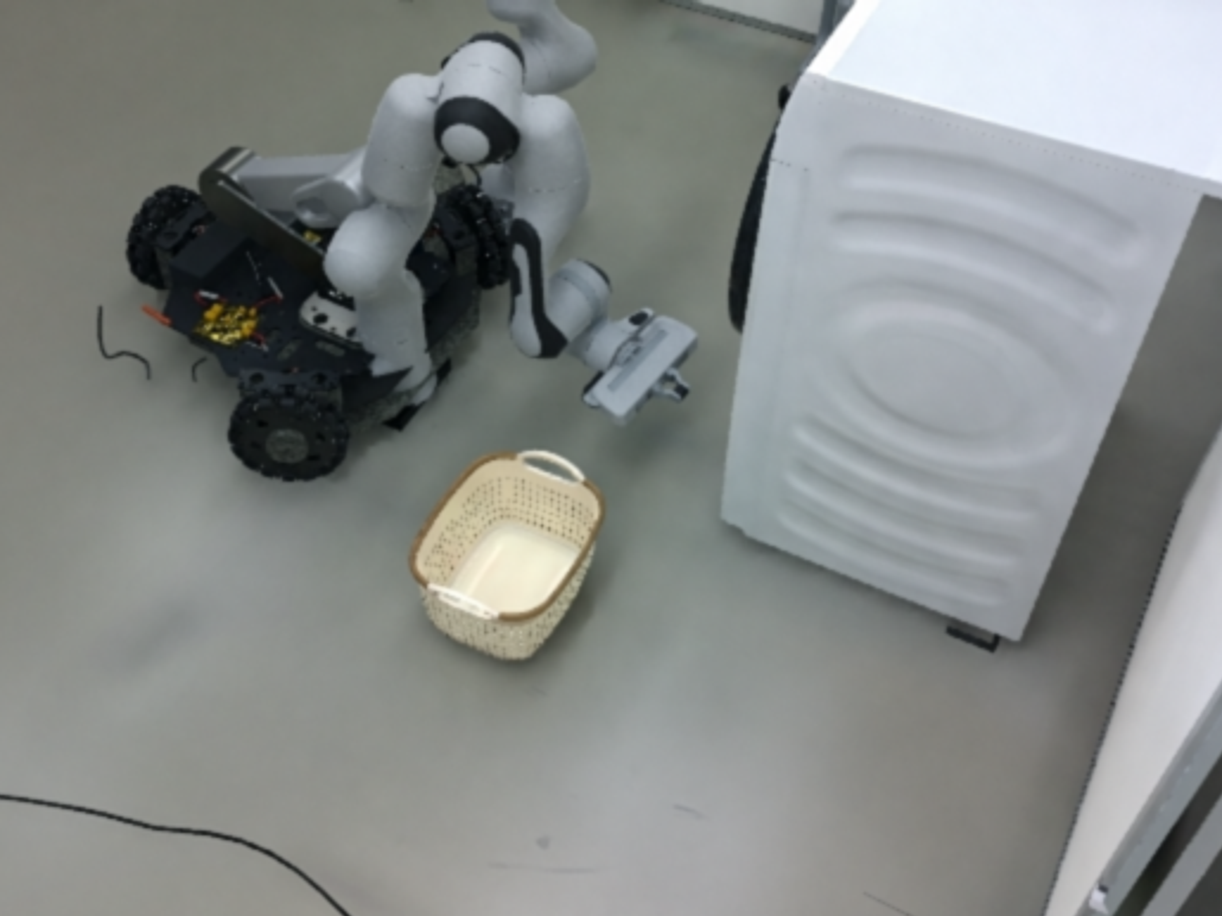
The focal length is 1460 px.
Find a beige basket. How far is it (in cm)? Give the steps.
Pixel: (501, 601)
Edge pixels: (453, 638), (561, 458)
Apparent size = √((561 − 453)² + (638 − 458)²) = 210 px
Actual size ≈ 31.9 cm
Distance from the camera = focal length × actual size / apparent size = 1460 × 31.9 / 210 = 221.8 cm
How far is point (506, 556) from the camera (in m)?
2.30
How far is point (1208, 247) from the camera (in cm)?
275.3
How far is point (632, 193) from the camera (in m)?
2.91
